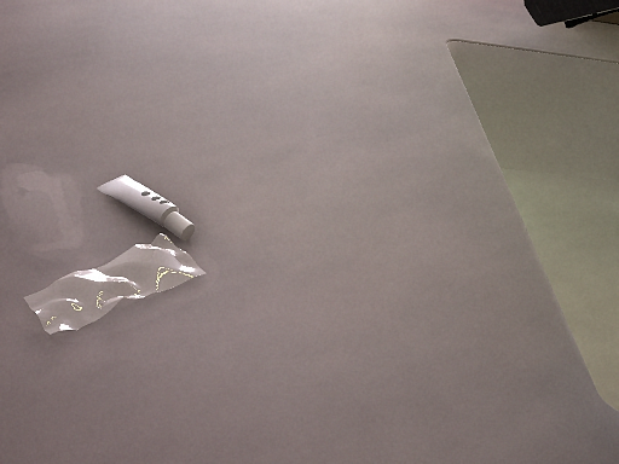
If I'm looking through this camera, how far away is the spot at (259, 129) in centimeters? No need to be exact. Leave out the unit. 42
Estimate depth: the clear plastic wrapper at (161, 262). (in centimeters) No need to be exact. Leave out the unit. 32
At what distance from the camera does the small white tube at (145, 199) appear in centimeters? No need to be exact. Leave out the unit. 34
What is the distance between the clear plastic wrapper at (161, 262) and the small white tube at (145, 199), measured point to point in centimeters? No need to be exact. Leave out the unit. 4
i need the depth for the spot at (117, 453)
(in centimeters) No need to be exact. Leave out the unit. 25
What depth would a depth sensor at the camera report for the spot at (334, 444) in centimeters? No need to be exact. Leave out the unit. 27
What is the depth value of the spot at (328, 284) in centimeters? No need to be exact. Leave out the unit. 33
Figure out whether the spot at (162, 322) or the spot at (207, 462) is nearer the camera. spot at (207, 462)
